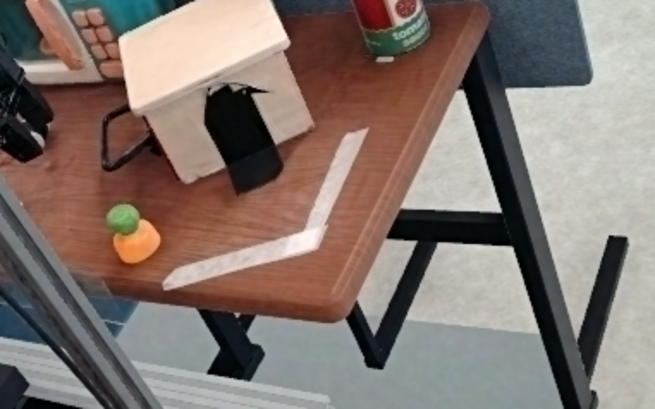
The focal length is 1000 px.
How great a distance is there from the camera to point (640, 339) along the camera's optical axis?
1.440 meters

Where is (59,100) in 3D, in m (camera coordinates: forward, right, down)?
(1.121, -0.307, -0.119)

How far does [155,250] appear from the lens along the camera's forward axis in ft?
2.795

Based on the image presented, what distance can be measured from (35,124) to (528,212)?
21.04 inches

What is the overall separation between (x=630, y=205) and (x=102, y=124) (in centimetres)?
96.9

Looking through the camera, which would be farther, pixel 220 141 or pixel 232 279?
pixel 220 141

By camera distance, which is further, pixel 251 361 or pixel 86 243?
pixel 251 361

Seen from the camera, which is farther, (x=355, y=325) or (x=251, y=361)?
(x=251, y=361)

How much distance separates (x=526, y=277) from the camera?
1169 mm

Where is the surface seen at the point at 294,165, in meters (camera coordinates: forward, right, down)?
(0.876, -0.029, -0.034)

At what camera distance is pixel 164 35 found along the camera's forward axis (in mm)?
923

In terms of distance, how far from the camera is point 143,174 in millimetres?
947

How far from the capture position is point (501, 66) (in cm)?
103.0

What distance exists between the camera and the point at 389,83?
3.022 feet

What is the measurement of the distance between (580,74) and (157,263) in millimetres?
457

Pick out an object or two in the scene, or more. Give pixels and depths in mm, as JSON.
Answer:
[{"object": "cream box", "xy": [229, 83], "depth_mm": 858}, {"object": "drawer", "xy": [146, 141], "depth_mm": 908}, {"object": "orange green toy", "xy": [134, 244], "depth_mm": 838}]

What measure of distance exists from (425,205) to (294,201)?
97.5 cm

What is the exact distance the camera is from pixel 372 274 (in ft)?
5.605
